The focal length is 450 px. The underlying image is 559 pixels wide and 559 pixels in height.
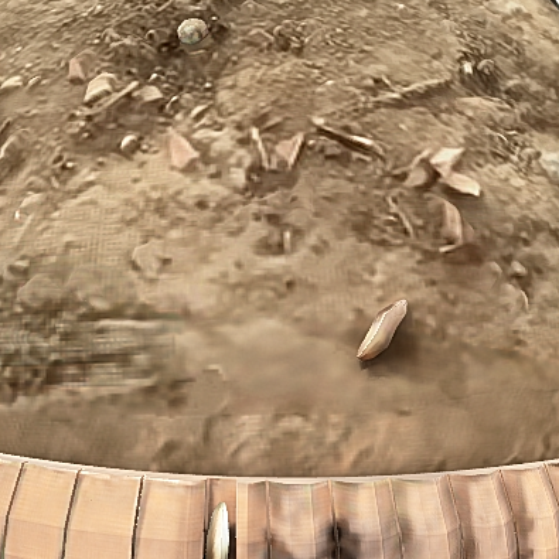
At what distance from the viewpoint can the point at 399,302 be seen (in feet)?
0.519

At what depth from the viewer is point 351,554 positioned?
0.379 feet

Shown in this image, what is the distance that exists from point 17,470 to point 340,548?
0.107 m

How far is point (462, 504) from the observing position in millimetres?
129

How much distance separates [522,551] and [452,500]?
0.106 ft

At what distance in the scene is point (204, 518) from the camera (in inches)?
4.87

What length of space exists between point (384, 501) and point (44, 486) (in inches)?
4.30

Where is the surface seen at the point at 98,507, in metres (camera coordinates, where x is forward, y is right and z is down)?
(0.118, -0.056, 0.068)

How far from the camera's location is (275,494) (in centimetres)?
13.0

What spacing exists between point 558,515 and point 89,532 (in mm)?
157

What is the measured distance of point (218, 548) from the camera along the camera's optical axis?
11.3 centimetres

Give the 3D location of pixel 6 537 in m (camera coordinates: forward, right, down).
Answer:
(0.106, -0.086, 0.076)

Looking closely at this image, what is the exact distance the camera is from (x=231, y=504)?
129 mm

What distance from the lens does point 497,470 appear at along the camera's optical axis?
140mm

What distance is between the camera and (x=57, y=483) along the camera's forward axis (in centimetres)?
12.2

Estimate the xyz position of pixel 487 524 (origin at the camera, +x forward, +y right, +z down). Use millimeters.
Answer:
(119, 66, 78)
